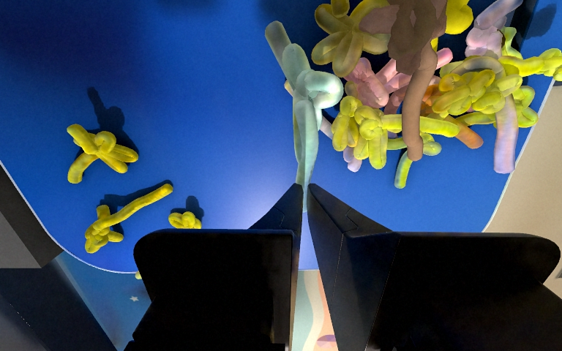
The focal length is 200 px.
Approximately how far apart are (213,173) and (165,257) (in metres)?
0.129

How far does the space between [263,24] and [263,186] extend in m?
0.108

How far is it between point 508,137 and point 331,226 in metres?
0.131

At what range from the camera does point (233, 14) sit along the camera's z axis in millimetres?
118

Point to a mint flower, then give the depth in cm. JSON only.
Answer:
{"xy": [308, 88], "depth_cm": 7.6}

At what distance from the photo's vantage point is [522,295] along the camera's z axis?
0.111ft

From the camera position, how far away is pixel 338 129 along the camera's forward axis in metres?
0.119

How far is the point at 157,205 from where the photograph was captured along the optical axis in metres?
0.175

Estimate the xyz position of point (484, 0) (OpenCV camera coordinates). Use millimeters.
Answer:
(112, -97, 112)

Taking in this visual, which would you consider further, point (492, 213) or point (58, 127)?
point (492, 213)

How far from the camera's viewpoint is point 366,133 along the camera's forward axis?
10.9 cm

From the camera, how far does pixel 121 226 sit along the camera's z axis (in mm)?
186

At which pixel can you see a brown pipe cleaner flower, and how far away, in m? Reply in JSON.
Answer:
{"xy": [420, 60], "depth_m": 0.086}

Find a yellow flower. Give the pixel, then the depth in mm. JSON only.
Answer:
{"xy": [113, 151], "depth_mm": 142}

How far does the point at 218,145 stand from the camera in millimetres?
151

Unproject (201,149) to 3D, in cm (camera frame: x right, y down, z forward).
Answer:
(-6.0, -2.0, 15.3)

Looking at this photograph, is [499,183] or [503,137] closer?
[503,137]

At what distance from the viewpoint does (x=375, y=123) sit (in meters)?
0.107

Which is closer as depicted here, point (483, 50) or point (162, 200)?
point (483, 50)

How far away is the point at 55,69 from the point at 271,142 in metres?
0.148
